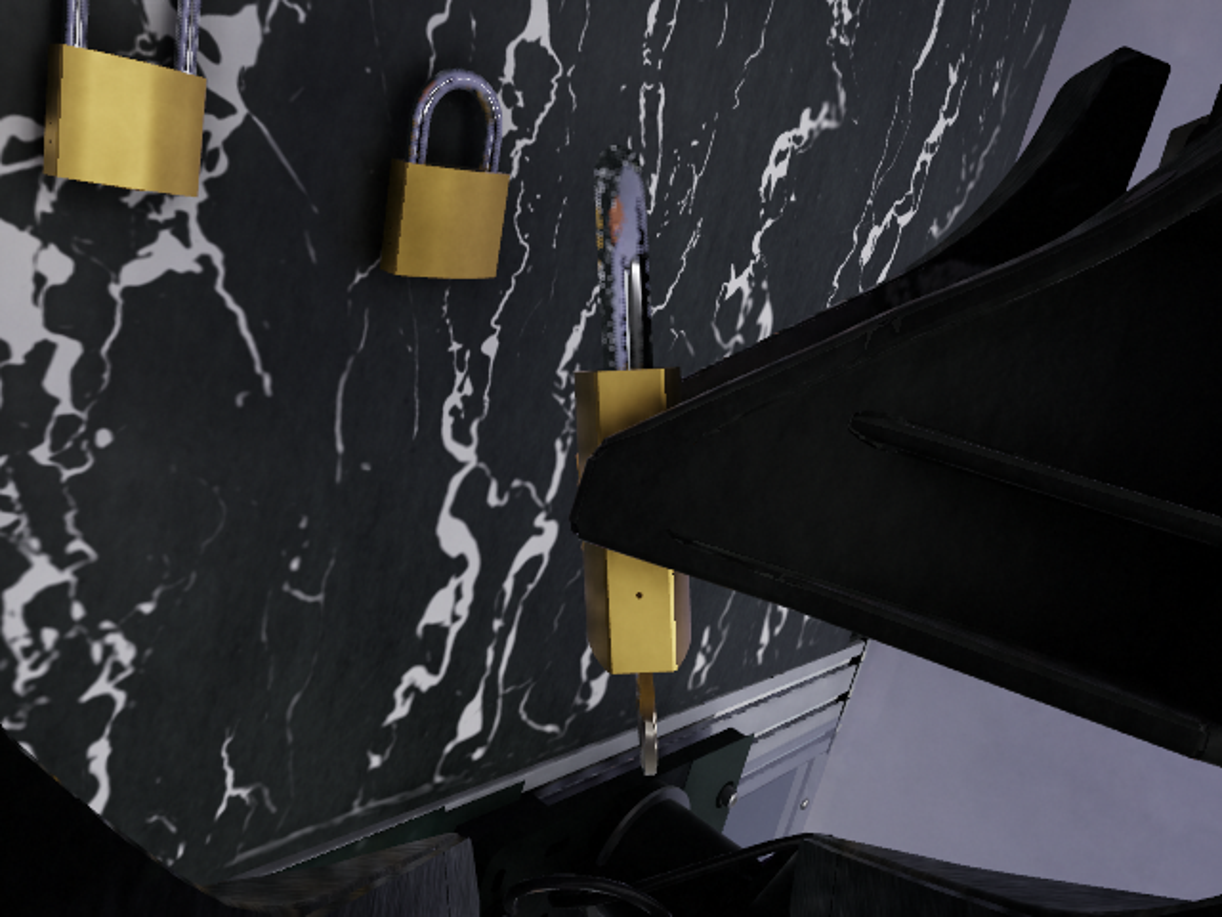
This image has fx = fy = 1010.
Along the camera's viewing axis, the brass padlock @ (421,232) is 0.28 meters out.
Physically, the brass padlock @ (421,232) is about 0.06 meters in length.
